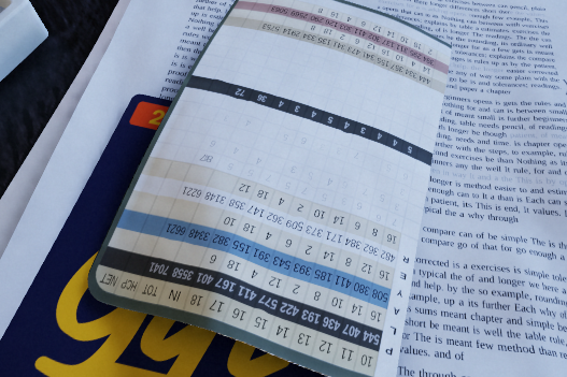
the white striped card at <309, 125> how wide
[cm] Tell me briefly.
That'd be about 9.9cm.
